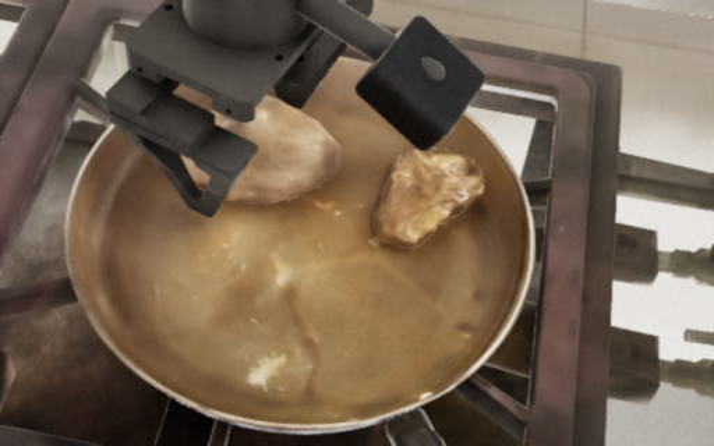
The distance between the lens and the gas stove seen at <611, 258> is 563 mm.
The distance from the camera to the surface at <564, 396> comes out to 509 mm.
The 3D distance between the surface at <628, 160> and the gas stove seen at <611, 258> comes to 108 mm.
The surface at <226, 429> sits 487 mm from the camera.
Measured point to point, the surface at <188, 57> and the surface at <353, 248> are 134 mm apart.
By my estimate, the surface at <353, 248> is 548 mm from the camera.
